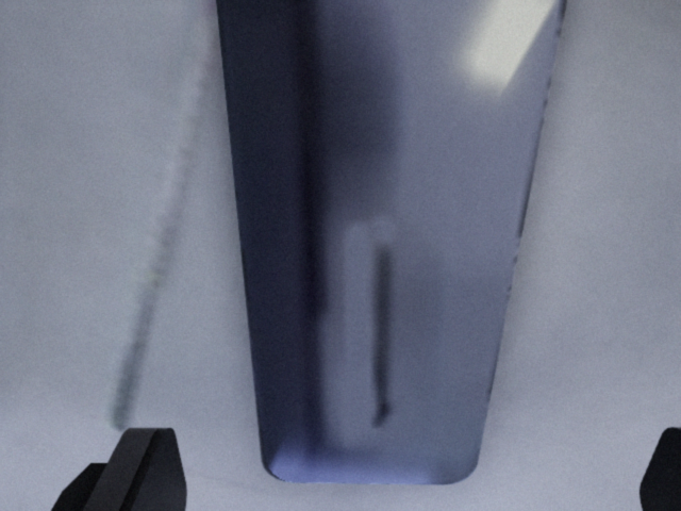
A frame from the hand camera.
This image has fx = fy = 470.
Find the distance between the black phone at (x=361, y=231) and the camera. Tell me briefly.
Close to 12.6 cm.
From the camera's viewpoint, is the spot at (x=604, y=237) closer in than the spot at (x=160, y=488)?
no
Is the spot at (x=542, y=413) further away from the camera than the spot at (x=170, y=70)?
yes
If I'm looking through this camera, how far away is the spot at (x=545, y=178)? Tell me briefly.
13.6 cm.
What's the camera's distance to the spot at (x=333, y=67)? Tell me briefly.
Roughly 10.8 cm.
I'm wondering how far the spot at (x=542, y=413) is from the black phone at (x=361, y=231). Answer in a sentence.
The distance is about 10.9 cm.
